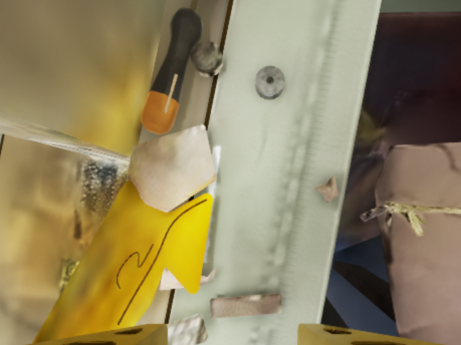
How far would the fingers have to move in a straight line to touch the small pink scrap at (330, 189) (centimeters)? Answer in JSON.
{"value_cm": 13.3}
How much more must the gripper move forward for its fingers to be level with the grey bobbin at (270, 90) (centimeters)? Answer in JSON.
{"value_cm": 11.3}
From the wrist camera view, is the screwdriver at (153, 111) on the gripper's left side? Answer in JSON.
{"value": true}
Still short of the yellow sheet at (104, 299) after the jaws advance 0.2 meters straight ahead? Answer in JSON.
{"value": false}
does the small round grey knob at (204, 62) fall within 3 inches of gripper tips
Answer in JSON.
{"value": false}
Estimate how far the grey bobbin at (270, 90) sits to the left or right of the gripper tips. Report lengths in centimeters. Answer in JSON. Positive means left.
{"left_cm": -2.9}
